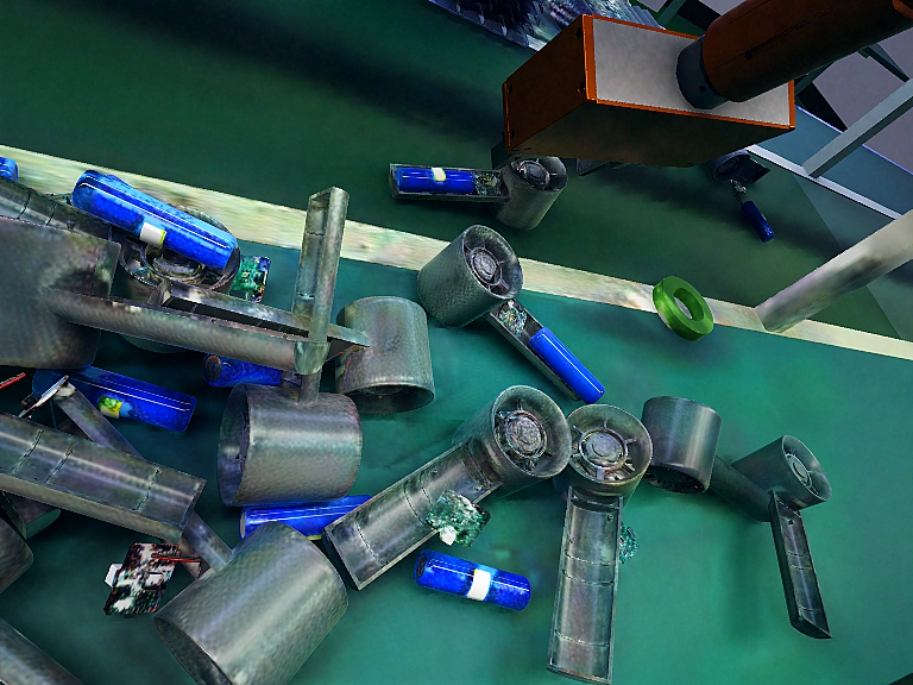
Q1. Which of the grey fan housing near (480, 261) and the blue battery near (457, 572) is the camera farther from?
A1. The farther one is the grey fan housing.

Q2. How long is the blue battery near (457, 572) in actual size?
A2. It's about 65 mm long.

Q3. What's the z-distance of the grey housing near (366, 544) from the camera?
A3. Estimated at 266 mm.

